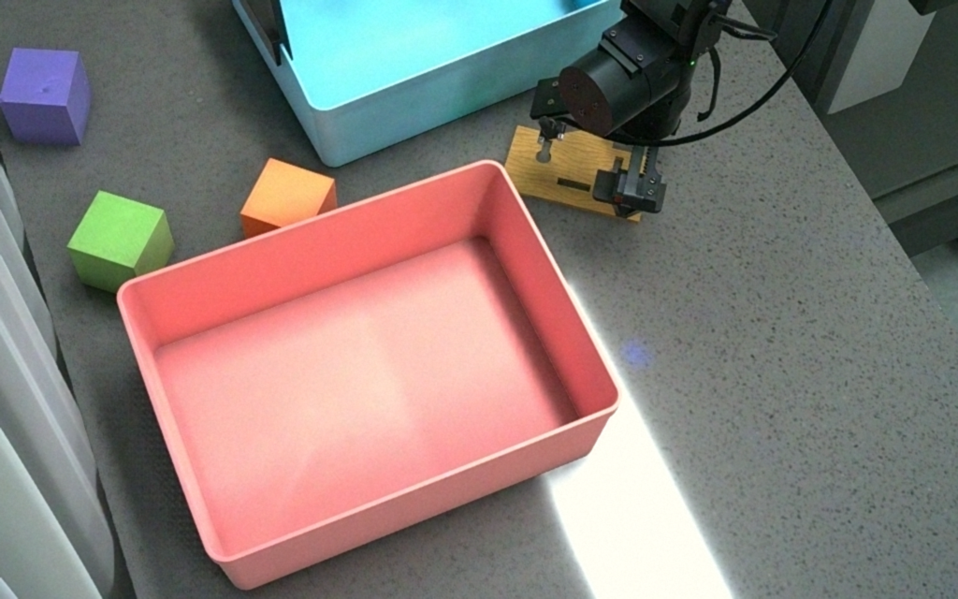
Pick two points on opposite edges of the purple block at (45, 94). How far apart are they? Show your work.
True size ≈ 8.6 cm
Edges: (43, 144), (48, 49)
Size in pixels = √((48 − 43)² + (144 − 49)²) = 95 px
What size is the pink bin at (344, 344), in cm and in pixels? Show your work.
True size ≈ 34.3 cm
Edges: (166, 443), (571, 292)
Size in pixels = √((571 − 166)² + (443 − 292)²) = 432 px
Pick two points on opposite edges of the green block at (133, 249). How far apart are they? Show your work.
True size ≈ 8.7 cm
Edges: (75, 231), (167, 260)
Size in pixels = √((167 − 75)² + (260 − 231)²) = 96 px
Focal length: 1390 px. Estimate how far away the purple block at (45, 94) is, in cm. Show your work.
Distance = focal length × true size ÷ size in pixels = 1390 × 8.6 ÷ 95 = 125.8 cm
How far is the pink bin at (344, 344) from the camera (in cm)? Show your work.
Distance = focal length × true size ÷ size in pixels = 1390 × 34.3 ÷ 432 = 110.4 cm
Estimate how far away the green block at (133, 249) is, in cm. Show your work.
Distance = focal length × true size ÷ size in pixels = 1390 × 8.7 ÷ 96 = 126.0 cm
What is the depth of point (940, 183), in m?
1.92
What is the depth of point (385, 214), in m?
1.16
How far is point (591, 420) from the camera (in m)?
1.05
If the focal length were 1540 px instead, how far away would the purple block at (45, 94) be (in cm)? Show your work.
Distance = focal length × true size ÷ size in pixels = 1540 × 8.6 ÷ 95 = 139.4 cm
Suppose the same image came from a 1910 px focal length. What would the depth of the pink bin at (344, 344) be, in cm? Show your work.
Distance = focal length × true size ÷ size in pixels = 1910 × 34.3 ÷ 432 = 151.7 cm
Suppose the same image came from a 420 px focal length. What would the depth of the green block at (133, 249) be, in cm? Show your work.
Distance = focal length × true size ÷ size in pixels = 420 × 8.7 ÷ 96 = 38.1 cm
